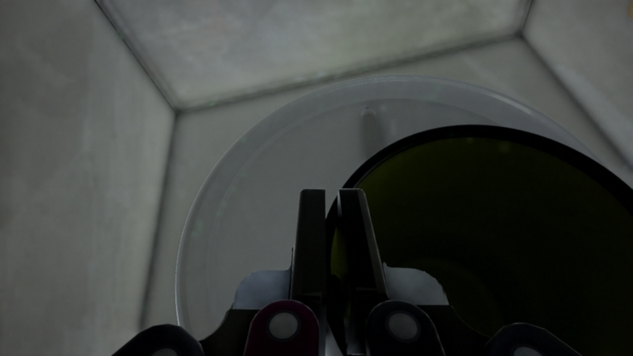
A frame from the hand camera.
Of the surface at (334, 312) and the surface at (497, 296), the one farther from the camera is the surface at (497, 296).
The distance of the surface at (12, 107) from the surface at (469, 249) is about 24 centimeters.
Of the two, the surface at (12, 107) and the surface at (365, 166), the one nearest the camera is the surface at (365, 166).
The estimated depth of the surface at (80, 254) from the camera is 19 centimeters.
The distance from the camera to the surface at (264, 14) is 28 centimeters.
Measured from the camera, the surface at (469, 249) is 18 centimeters away.
